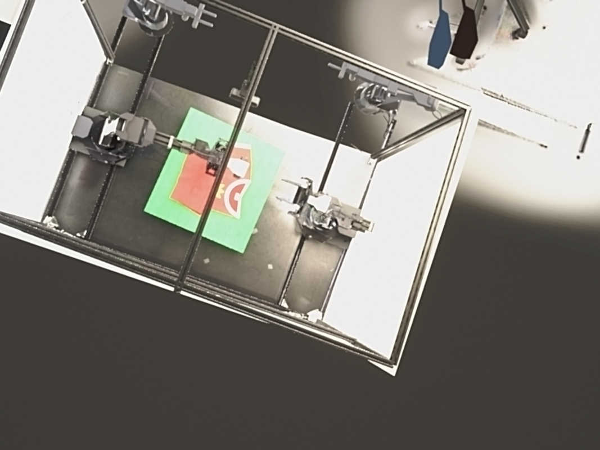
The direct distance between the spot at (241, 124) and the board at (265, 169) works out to 0.98 m.
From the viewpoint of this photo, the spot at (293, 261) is 2.73 m away.
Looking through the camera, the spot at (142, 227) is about 2.65 m away.
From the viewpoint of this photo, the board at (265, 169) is 2.68 m away.
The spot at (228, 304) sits 1.67 m from the camera.
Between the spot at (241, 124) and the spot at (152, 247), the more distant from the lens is the spot at (152, 247).
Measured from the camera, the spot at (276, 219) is 2.75 m away.
